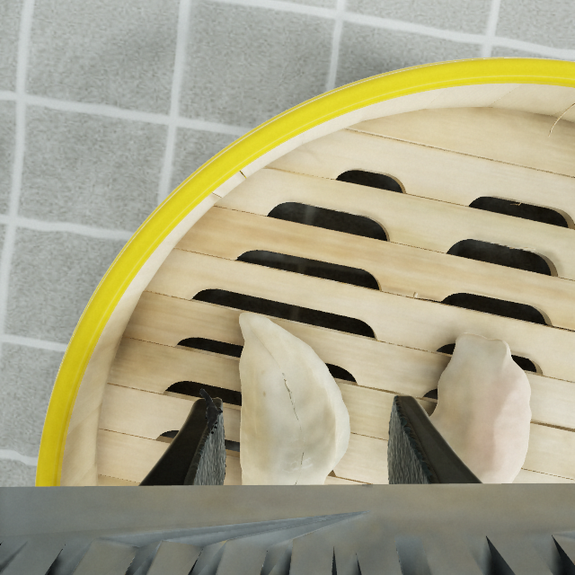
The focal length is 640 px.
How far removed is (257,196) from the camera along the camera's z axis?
17.9 cm

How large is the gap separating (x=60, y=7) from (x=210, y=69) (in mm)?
49

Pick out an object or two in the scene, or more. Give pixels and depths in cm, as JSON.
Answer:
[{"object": "cream white dumpling", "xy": [314, 418], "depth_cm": 16.2}]

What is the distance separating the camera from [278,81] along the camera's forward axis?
20.0 centimetres

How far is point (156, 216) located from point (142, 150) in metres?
0.07

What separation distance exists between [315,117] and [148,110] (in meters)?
0.08

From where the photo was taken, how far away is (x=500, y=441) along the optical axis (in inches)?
6.38

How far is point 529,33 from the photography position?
199mm

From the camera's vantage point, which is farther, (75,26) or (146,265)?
(75,26)

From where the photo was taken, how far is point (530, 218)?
0.20m

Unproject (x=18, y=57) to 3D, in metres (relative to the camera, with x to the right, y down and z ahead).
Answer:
(-0.083, -0.071, 0.197)

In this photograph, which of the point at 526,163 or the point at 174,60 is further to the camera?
the point at 174,60

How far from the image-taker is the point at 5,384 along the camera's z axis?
211mm

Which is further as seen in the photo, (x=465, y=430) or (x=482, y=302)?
(x=482, y=302)

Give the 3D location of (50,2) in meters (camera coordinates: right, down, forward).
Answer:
(-0.073, -0.088, 0.196)

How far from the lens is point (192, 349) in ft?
0.60

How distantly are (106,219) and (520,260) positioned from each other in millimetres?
134

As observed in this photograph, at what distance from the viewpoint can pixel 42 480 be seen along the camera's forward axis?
145 mm
